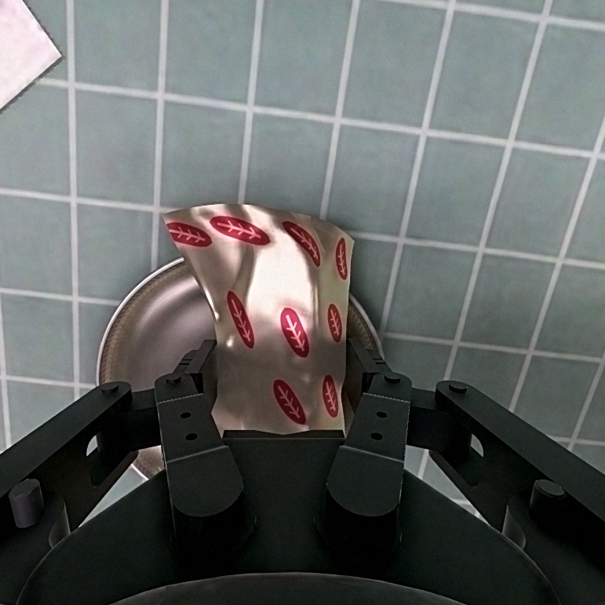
* **lens-to-surface at (388, 384) distance:** 110mm
* **the surface at (328, 362) depth estimate:** 141mm
* **the surface at (331, 290) range from camera:** 137mm
* **camera proximity the surface at (255, 260) vs the surface at (492, 498):** the surface at (492, 498)
